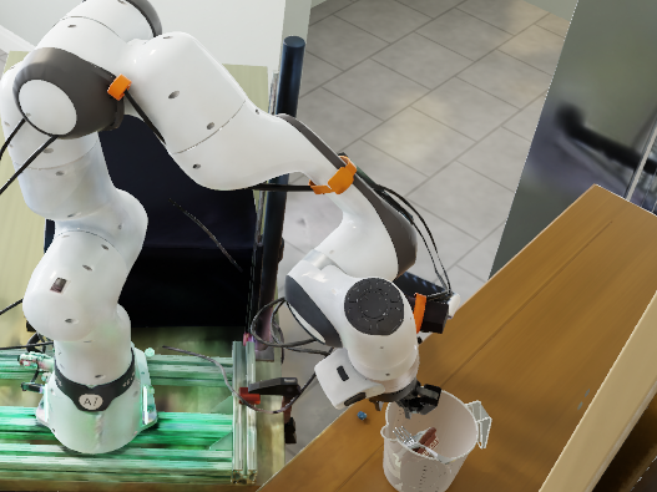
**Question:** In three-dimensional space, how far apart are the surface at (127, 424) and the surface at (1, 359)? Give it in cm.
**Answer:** 28

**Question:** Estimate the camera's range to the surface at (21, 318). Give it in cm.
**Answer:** 184

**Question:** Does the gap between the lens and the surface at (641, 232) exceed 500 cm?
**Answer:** no

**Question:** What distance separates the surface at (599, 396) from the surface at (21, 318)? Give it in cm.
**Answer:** 149

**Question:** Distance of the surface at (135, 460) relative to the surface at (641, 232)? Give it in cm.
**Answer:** 108

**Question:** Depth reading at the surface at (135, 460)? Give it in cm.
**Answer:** 160

